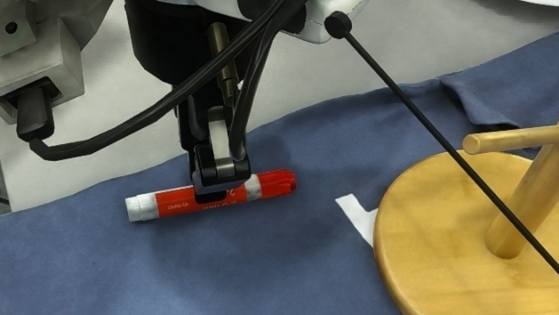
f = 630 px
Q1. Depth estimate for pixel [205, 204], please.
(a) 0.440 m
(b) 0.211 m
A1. a

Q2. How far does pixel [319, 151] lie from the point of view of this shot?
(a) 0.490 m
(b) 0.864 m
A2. a

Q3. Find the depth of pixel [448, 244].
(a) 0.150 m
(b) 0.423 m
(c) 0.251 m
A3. b

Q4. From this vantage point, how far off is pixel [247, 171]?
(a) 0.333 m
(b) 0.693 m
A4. a

